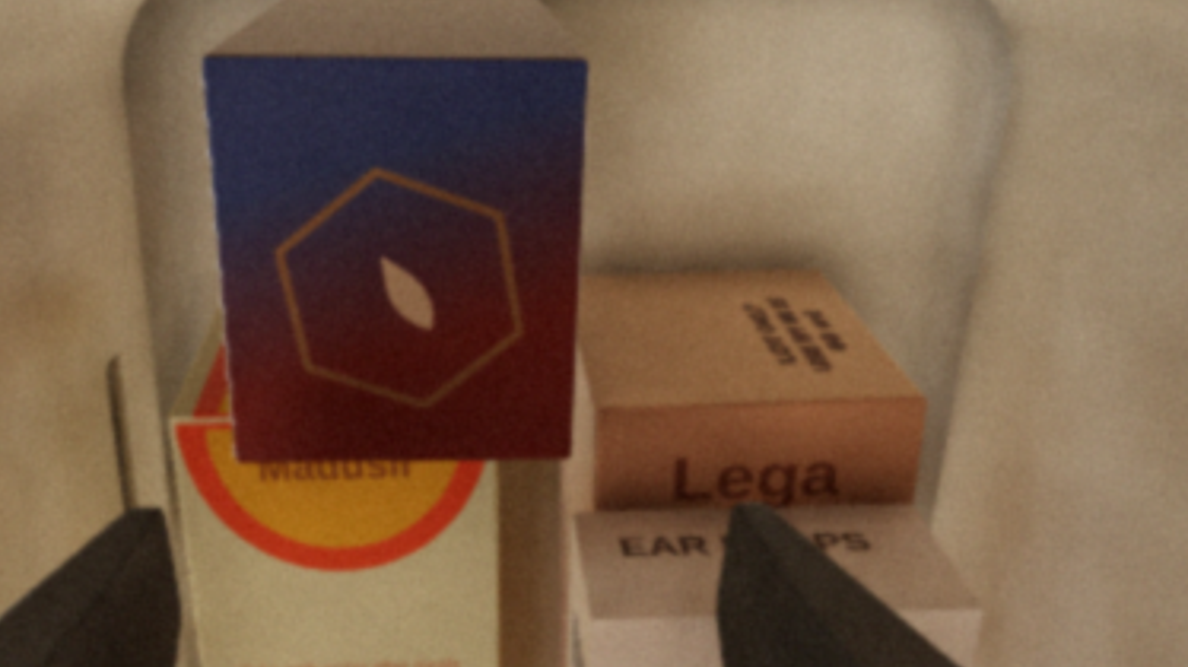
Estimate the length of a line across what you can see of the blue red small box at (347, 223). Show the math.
Actual size: about 3.6 cm
Endpoints: (216, 223), (580, 223)
Size in the image = 580 - 216 = 364 px
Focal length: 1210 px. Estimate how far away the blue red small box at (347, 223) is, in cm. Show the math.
Depth = focal length * actual size / size in the image = 1210 * 3.6 / 364 = 12.0 cm
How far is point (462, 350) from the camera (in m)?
0.127
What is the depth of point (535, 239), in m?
0.122
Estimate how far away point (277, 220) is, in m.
0.120
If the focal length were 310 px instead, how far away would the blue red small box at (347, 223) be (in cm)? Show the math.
Depth = focal length * actual size / size in the image = 310 * 3.6 / 364 = 3.1 cm
